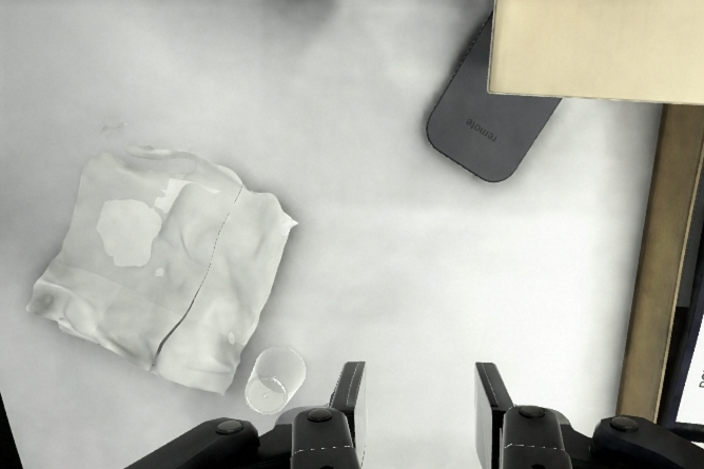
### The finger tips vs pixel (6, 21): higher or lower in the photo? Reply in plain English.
In the photo, the finger tips appear lower than pixel (6, 21).

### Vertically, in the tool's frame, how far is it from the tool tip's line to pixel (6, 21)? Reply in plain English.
Move 5.2 in up.

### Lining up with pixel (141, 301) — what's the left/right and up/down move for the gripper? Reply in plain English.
It needs 5.4 in left and 0.0 in up.

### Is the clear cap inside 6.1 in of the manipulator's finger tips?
Yes

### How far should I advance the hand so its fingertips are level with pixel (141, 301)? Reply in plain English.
About 4.7 in, forward only.

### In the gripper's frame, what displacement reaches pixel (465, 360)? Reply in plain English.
Move 1.1 in right, 1.4 in down and 5.1 in forward.

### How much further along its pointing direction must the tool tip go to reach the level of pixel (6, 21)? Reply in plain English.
Looks like 5.0 in.

